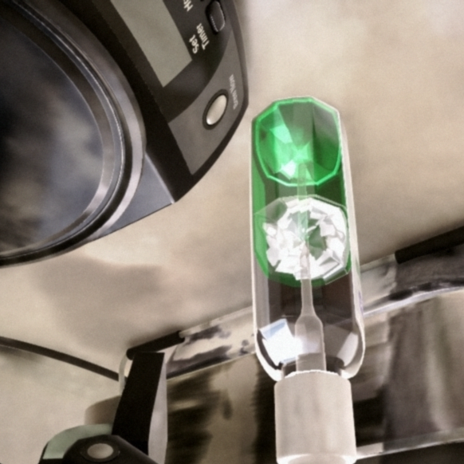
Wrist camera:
[request] Starting from the current fingertip position, how should the arm move in the gripper frame to reach the surface at x=1, y=440?
A: right 18 cm, down 19 cm and forward 28 cm
B: left 18 cm, down 19 cm and forward 28 cm
C: right 18 cm, up 19 cm and forward 28 cm
D: left 18 cm, up 19 cm and forward 28 cm
[reply] B
